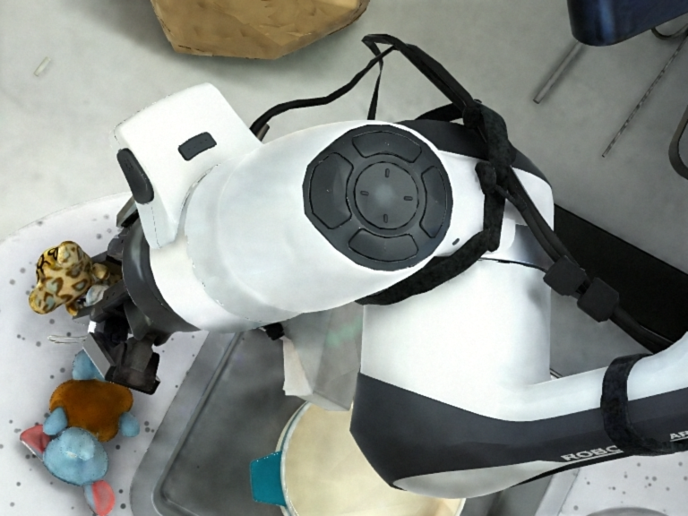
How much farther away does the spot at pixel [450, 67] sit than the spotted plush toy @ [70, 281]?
approx. 0.71 meters
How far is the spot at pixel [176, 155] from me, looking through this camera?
approx. 1.01 meters
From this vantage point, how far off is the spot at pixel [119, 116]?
approx. 1.81 meters
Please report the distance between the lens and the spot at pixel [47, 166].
approx. 1.80 meters
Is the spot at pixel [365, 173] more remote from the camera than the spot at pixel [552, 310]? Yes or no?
no
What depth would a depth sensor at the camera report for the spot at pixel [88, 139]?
approx. 1.81 meters
